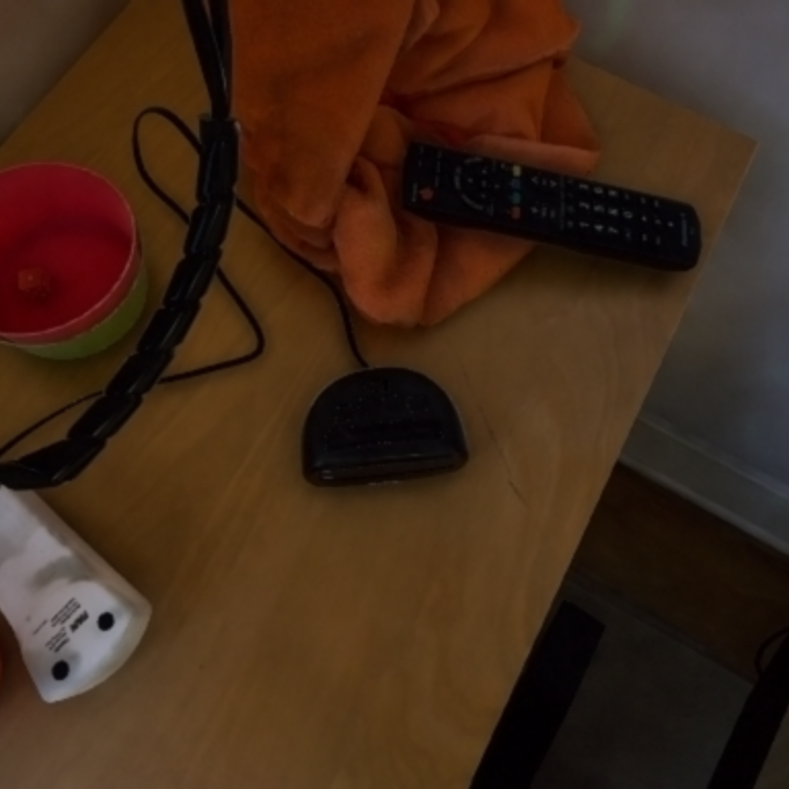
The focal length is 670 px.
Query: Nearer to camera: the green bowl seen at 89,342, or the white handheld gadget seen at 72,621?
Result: white handheld gadget
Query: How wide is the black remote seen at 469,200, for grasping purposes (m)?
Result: 0.050
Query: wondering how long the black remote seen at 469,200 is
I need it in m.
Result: 0.212
